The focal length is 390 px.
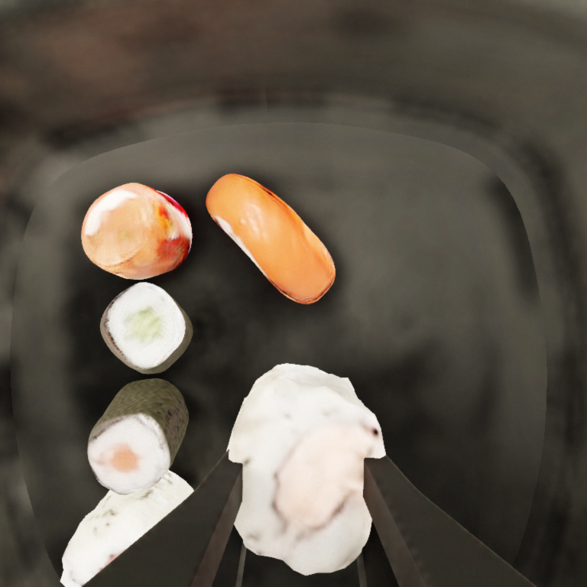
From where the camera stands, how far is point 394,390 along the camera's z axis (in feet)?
0.585

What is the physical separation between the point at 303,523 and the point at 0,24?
6.46 inches

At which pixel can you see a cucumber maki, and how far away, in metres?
[154,338], 0.142 metres

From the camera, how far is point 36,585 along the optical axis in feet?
0.610

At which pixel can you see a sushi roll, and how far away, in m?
(299,488), 0.089 m

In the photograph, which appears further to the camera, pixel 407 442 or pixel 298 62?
pixel 407 442

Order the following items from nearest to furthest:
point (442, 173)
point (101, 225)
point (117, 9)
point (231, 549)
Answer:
point (231, 549), point (117, 9), point (101, 225), point (442, 173)

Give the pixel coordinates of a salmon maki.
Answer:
[124,450]

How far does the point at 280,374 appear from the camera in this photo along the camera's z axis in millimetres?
103

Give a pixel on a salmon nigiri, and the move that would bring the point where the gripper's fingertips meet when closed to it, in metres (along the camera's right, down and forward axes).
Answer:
[315,274], offset (0.006, -0.051, 0.043)

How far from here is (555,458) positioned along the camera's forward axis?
179 millimetres

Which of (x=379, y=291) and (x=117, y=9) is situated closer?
(x=117, y=9)

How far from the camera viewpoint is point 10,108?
14.7cm

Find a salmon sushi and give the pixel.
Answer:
(162, 240)

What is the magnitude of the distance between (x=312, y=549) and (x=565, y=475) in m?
0.150

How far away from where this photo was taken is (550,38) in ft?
0.400

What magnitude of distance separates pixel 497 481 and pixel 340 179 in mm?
156

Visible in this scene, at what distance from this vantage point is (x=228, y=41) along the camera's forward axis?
0.453 ft

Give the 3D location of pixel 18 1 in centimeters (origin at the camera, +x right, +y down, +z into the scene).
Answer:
(-8.0, -8.5, 11.4)

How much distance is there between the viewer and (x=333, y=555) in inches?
3.54

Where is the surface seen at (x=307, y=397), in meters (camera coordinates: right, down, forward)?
(0.003, 0.024, 0.088)

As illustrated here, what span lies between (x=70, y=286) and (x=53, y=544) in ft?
0.407
